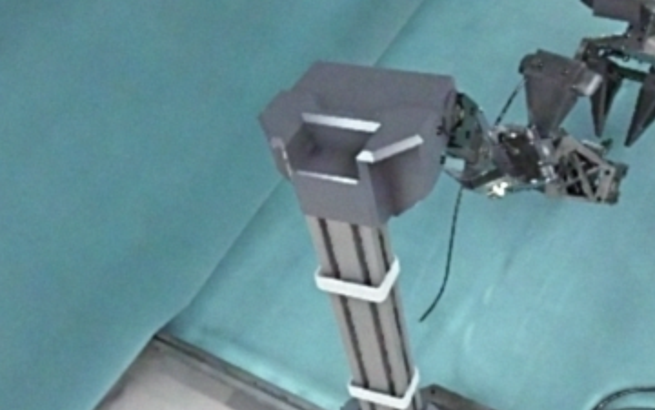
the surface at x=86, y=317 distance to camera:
829 millimetres
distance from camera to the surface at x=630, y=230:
815 millimetres
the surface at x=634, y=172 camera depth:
863 millimetres
